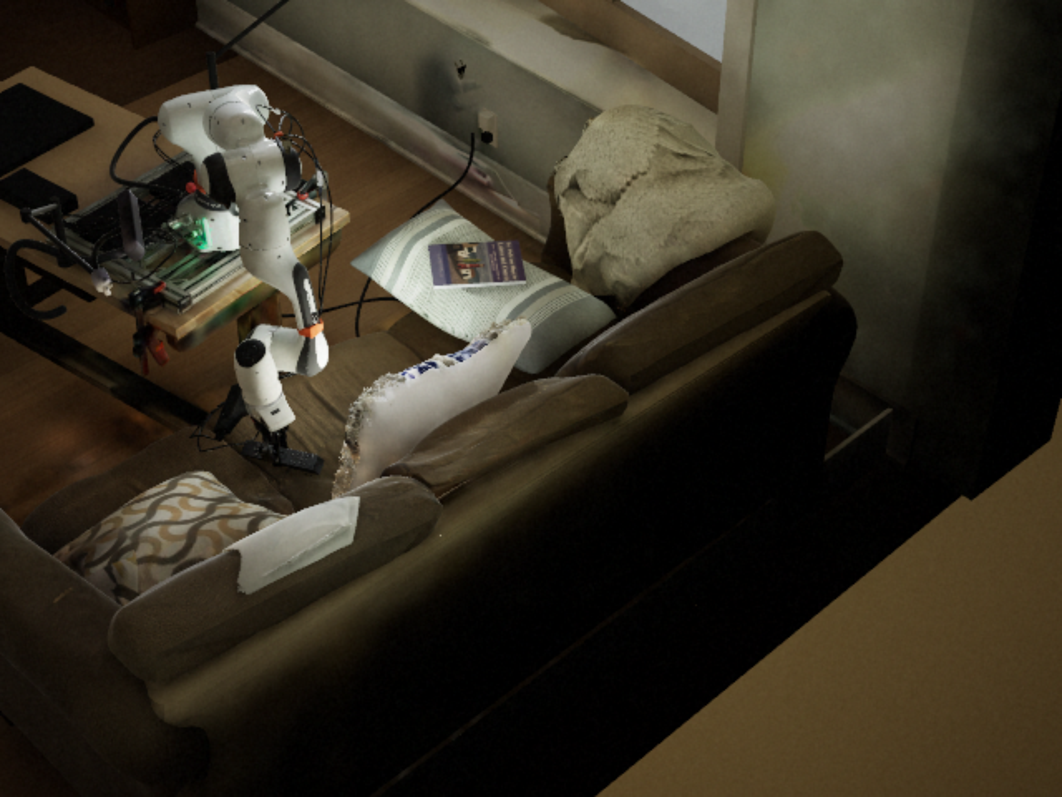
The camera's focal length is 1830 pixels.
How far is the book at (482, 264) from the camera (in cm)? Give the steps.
Physical size ≈ 23.1 cm
Opposite edges: (430, 267), (522, 262)
Apparent size = √((522 − 430)² + (267 − 262)²) = 92 px
Distance = focal length × physical size / apparent size = 1830 × 23.1 / 92 = 459.5 cm
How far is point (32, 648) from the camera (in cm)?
350.1
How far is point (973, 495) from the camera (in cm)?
484.4
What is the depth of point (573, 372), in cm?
409.6
